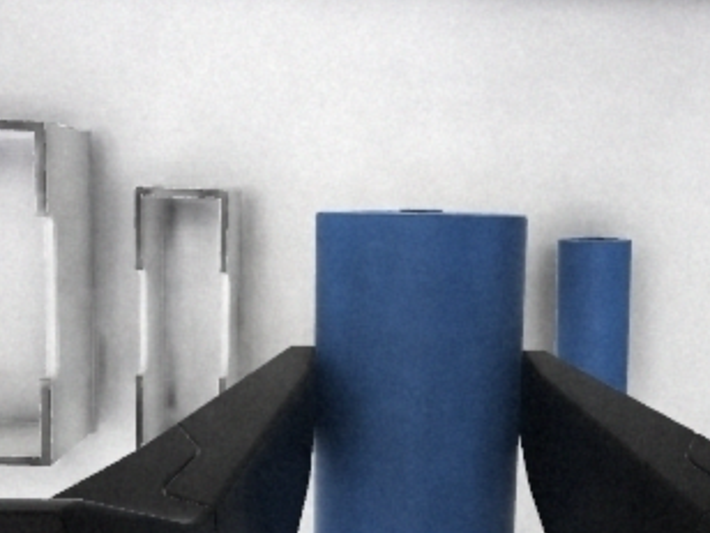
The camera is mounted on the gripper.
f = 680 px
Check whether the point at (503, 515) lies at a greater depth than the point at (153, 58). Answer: no
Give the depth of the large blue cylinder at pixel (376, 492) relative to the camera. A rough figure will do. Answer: Roughly 4 inches.
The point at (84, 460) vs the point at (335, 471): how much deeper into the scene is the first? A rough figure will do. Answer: I'd say 2 inches.
